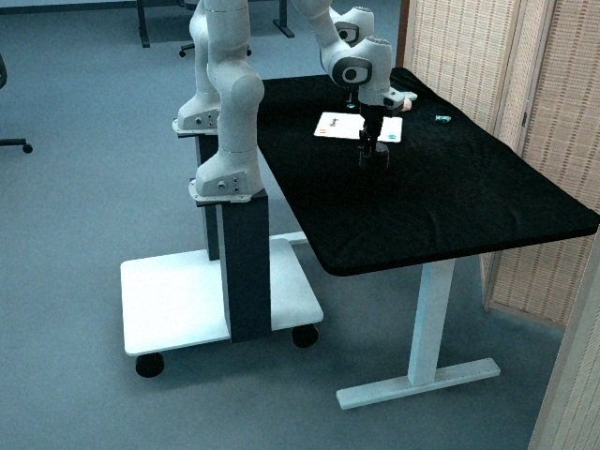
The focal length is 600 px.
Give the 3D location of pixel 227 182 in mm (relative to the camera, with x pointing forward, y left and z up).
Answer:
(1738, 209, 123)

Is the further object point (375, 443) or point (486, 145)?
point (486, 145)

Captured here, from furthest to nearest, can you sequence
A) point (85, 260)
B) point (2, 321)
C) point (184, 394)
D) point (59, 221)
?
point (59, 221) > point (85, 260) > point (2, 321) > point (184, 394)

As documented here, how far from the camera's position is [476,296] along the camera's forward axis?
100.28 inches

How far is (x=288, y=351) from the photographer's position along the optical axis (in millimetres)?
2265

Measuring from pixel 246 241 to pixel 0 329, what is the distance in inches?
46.42

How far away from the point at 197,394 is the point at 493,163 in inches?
49.84

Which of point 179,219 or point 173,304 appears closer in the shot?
point 173,304

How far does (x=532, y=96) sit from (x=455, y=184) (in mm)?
437

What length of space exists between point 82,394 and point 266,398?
637 millimetres

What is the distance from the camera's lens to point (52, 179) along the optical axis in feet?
11.20

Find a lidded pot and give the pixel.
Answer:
[378, 165]

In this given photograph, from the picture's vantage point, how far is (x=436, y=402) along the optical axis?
206.0 centimetres

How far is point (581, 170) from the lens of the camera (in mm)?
2023

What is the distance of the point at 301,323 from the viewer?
215.1 cm

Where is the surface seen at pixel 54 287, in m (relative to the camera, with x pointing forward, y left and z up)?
(2.582, 1.048, -0.267)

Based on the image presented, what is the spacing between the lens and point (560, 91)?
6.380 ft

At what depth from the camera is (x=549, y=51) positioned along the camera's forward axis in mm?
1903
